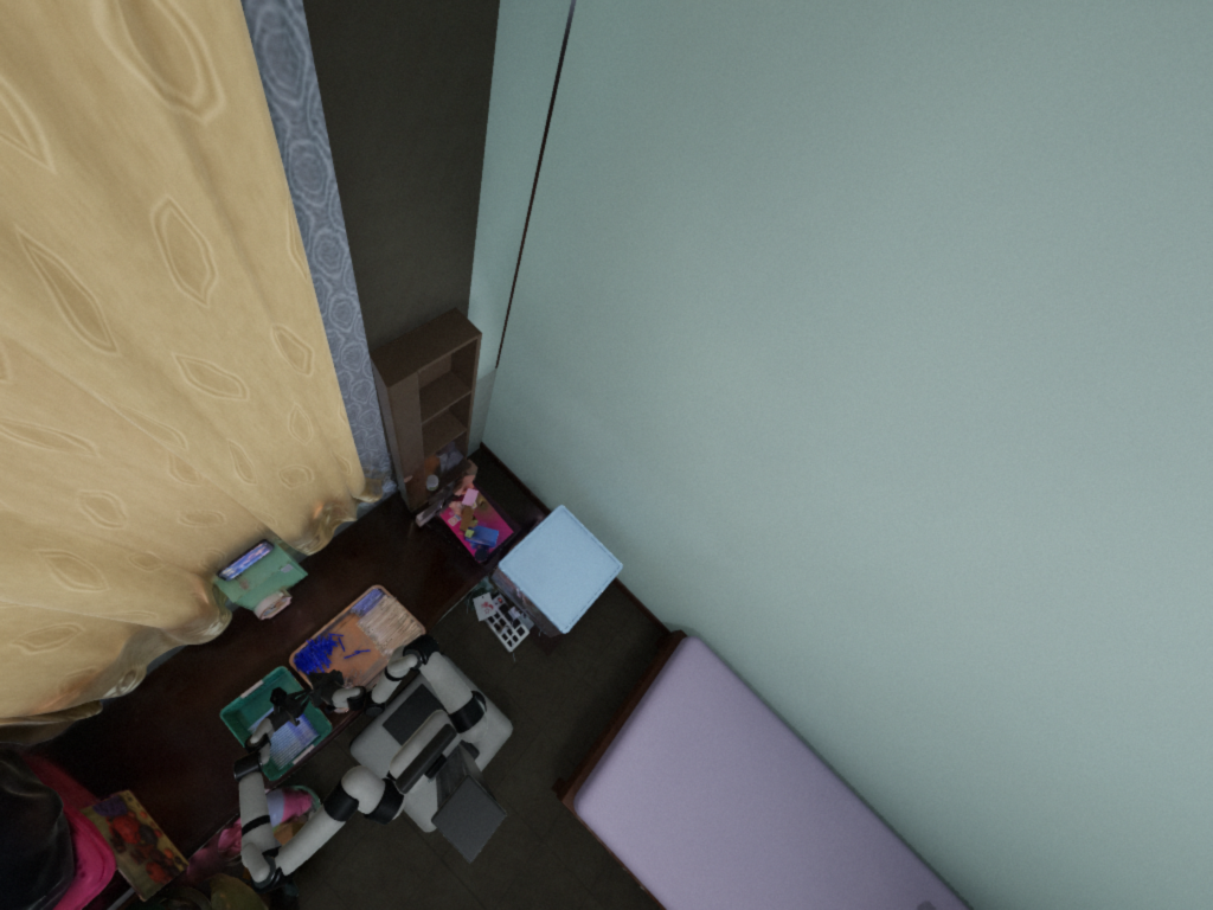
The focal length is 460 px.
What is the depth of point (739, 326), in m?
1.147
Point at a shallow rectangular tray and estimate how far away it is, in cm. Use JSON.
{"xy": [367, 675], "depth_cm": 177.1}
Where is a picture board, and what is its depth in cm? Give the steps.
Location: (129, 847)
Edge pixels: (101, 801), (166, 883)
Size in pixels = √((166 − 101)² + (883 − 801)²) = 105 px
True size ≈ 30.4 cm
Depth = focal length × true size ÷ size in pixels = 460 × 30.4 ÷ 105 = 133.2 cm
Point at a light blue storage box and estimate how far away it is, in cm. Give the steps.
Location: (538, 571)
Edge pixels: (520, 610), (594, 536)
Size in pixels = √((594 − 520)² + (610 − 536)²) = 105 px
True size ≈ 49.0 cm
Depth = focal length × true size ÷ size in pixels = 460 × 49.0 ÷ 105 = 214.7 cm
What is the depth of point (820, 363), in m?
1.069
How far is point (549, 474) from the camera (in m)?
2.361
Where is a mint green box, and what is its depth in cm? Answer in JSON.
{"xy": [265, 576], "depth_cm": 159.4}
